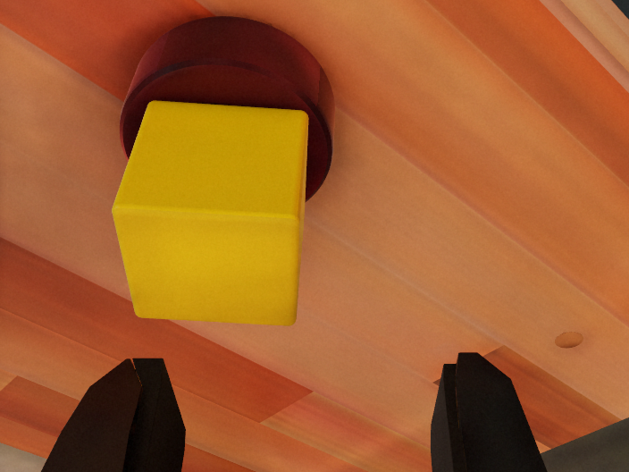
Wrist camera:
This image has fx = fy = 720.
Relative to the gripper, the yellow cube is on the left.
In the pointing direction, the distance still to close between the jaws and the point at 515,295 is 6cm.
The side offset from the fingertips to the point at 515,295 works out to 5cm right.
